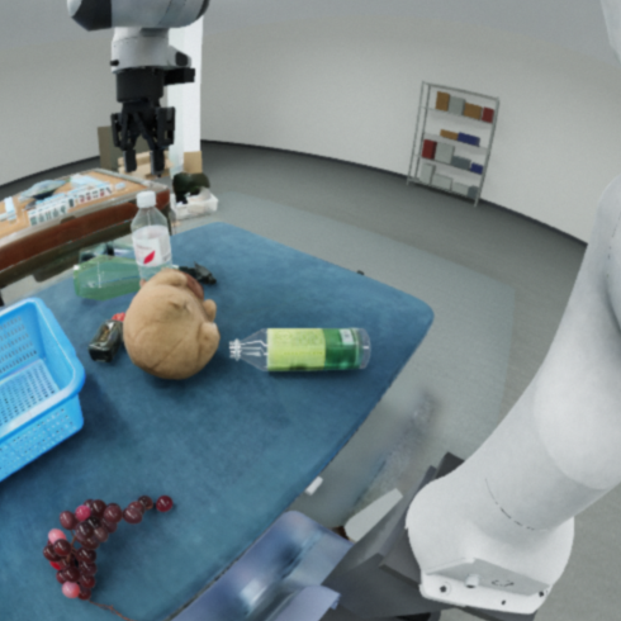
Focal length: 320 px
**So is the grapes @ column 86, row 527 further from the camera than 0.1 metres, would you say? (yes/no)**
yes

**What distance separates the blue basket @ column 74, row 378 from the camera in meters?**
~0.291 metres

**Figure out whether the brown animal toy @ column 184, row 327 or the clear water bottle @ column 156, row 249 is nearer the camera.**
the brown animal toy

